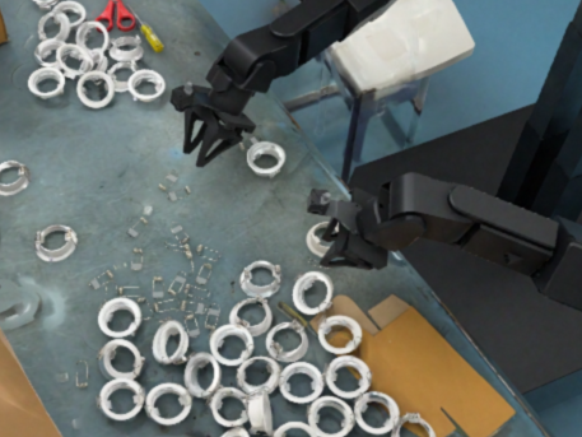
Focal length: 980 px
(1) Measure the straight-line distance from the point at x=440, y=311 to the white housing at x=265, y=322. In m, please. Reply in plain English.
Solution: Looks like 0.26 meters.
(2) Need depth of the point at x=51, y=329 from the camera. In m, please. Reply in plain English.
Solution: Maybe 1.41 meters.
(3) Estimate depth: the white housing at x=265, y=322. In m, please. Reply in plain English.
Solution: Estimated at 1.43 meters.
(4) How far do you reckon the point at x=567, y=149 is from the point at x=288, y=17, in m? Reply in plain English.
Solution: approx 0.60 meters
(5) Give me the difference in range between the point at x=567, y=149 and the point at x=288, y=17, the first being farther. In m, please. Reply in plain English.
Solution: It's 0.29 meters farther away.
